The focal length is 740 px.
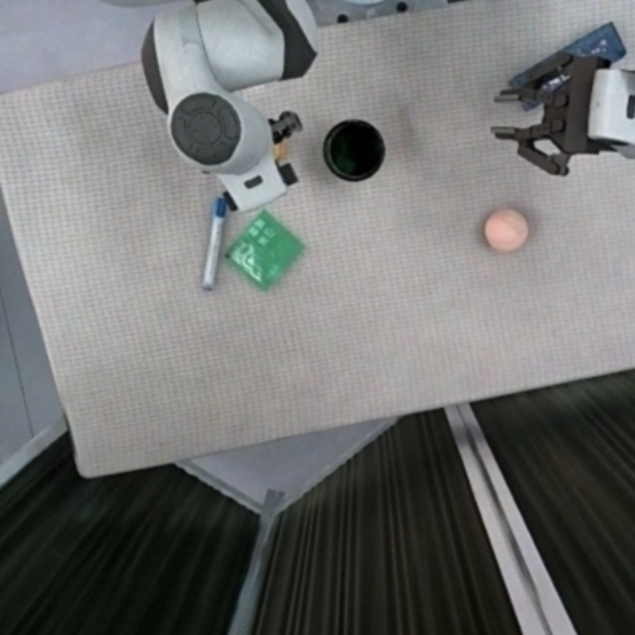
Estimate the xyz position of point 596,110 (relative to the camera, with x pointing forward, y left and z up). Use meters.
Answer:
(0.647, -0.257, 0.191)

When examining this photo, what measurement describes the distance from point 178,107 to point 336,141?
406 millimetres

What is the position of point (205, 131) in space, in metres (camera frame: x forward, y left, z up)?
(0.730, 0.110, 0.185)

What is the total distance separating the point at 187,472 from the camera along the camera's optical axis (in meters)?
1.815

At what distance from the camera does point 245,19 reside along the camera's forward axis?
0.735 m

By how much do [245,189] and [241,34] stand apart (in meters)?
0.196

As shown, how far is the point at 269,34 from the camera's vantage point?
28.35 inches

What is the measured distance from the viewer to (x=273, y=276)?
1130mm

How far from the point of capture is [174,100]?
2.393 feet

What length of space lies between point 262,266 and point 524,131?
0.472 metres

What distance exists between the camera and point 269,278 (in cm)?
113.1

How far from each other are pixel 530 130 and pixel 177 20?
39.3cm

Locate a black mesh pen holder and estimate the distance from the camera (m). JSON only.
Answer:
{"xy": [348, 145], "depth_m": 1.091}

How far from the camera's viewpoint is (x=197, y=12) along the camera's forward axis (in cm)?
74.8

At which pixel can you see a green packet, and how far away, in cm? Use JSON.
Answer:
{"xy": [260, 245], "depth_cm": 112.2}

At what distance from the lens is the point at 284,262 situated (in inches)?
44.32

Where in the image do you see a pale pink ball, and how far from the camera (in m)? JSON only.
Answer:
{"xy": [501, 235], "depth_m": 1.045}
